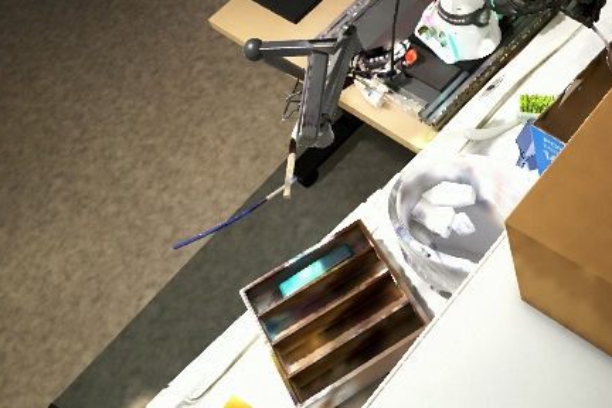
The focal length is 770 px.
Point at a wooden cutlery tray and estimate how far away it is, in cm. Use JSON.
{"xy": [318, 342], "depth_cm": 144.0}
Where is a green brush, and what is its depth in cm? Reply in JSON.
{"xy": [529, 111], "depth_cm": 159.5}
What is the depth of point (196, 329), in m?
2.651
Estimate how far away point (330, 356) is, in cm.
137.3
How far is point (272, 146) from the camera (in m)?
3.051
